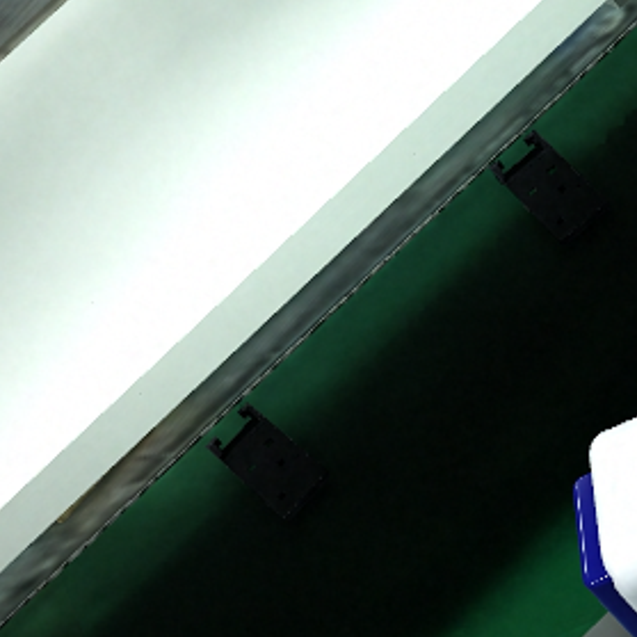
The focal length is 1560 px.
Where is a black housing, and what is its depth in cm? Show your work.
Location: (553, 206)
Edge pixels: (527, 210), (570, 166)
Span in the image = √((570 - 527)² + (210 - 166)²) = 62 px
Actual span ≈ 7.7 cm
Distance = focal length · actual span / span in the image = 1560 · 7.7 / 62 = 193.7 cm
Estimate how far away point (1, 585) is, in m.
2.130
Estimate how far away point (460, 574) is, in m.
1.595
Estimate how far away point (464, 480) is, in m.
1.694
